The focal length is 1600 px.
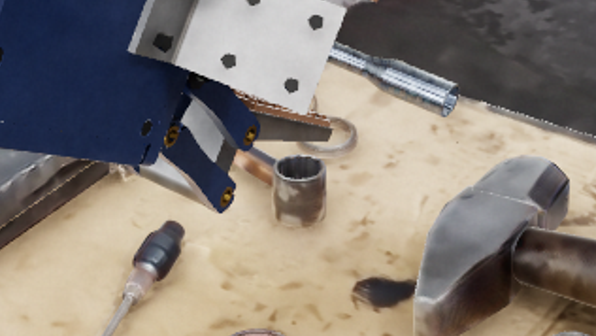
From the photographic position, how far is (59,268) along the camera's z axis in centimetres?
83.4

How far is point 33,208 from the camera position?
0.85 meters

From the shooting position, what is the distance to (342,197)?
0.88 metres

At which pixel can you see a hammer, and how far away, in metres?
(500, 255), 0.778 metres

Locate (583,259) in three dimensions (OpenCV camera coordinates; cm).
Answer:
(13.7, 4.4, 76.8)

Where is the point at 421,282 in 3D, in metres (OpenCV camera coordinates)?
(0.059, 0.055, 0.768)

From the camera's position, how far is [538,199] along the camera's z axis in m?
0.81

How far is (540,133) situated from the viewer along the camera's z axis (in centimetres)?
93.2

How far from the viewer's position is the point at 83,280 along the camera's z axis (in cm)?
82.6

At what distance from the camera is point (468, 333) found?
2.579 feet

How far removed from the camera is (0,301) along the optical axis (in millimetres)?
814
